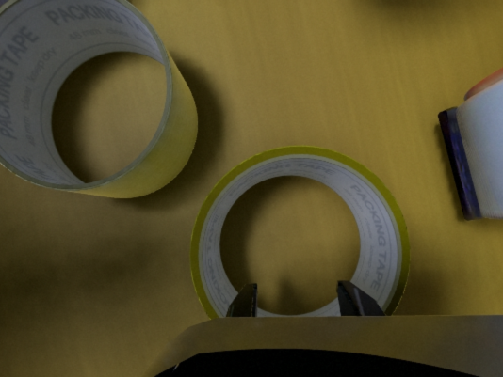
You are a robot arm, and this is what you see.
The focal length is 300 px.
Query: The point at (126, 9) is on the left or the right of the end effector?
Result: Left.
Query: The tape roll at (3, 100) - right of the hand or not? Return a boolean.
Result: False
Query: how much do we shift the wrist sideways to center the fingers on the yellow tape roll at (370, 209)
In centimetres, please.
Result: 3.3 cm right.
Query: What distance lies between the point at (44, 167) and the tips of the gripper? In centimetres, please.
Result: 12.8 cm.
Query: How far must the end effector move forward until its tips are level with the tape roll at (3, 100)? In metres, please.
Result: 0.051 m.
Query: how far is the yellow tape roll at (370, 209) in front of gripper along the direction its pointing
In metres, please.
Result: 0.026 m.
